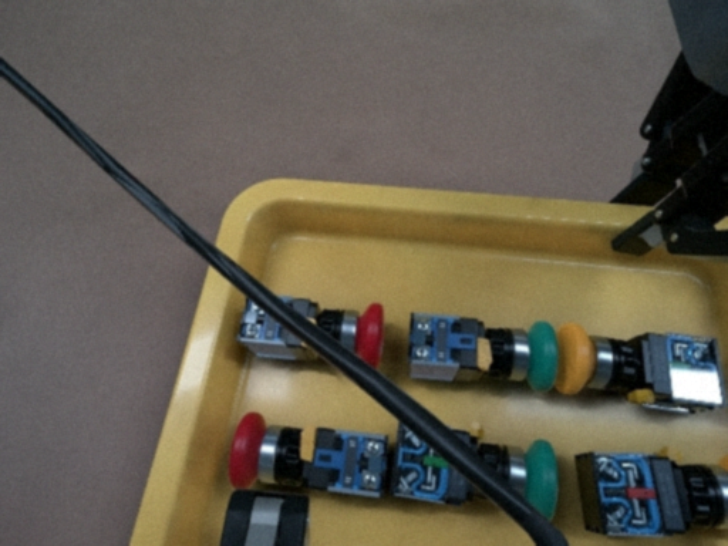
What depth does the camera see the spot at pixel (560, 370) at? Reply in plain English.
Answer: Looks like 255 millimeters.
Compared with the spot at pixel (43, 485), is the spot at pixel (644, 87) farther from the camera?
Answer: Yes.
Which is farther away in this picture, the spot at pixel (219, 104) or the spot at pixel (701, 438)? Reply in plain English.
Answer: The spot at pixel (219, 104) is deeper.
